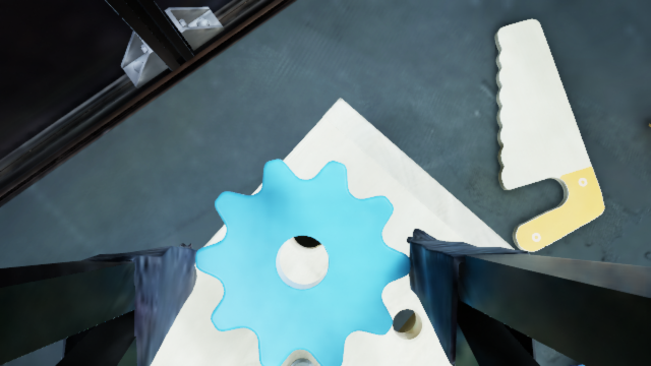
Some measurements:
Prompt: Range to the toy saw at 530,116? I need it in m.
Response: 0.309m

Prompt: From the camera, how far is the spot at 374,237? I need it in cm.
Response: 10.1cm

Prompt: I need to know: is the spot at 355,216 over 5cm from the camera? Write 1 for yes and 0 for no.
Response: 1

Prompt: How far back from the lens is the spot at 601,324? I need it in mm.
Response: 43mm

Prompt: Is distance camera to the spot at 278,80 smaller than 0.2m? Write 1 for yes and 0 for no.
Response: 0

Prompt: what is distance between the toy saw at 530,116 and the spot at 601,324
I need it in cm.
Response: 30.3cm

